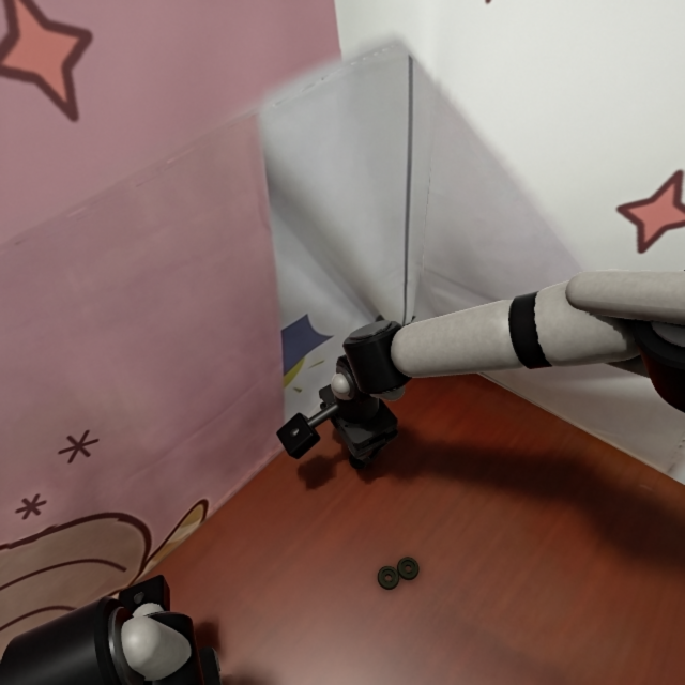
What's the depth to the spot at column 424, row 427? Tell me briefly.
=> Roughly 81.2 cm from the viewpoint.
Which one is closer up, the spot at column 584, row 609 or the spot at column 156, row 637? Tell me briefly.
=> The spot at column 156, row 637 is closest.
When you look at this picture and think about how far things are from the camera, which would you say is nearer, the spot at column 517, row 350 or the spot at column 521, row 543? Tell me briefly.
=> The spot at column 517, row 350, it seems.
